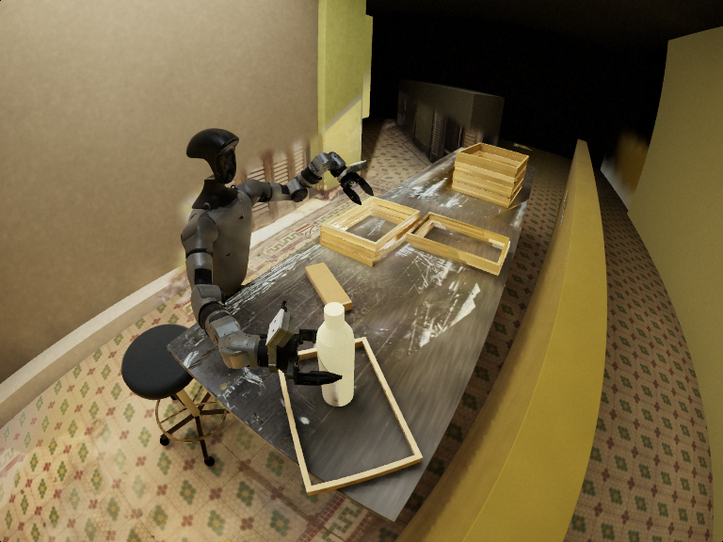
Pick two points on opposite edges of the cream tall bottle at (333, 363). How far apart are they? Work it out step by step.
True size ~ 6.0 cm
Endpoints: (318, 363), (353, 363)
Size in the image = 353 - 318 = 35 px
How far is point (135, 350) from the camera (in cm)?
92.4
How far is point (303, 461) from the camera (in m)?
0.457
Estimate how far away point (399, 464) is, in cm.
45.9
